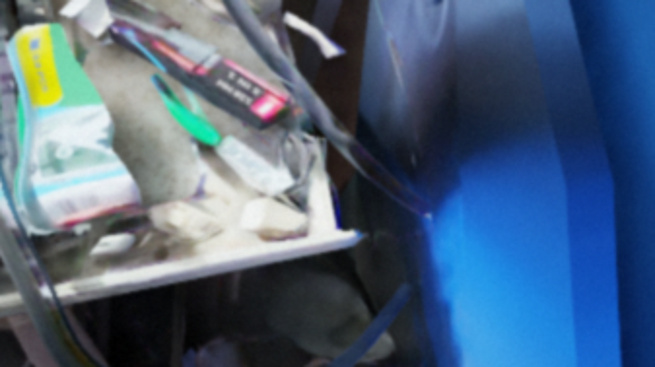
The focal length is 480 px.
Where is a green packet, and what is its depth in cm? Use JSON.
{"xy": [74, 134], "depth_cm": 22.6}
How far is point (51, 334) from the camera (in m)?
0.222
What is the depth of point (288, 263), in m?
0.618
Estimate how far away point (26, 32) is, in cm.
22.9
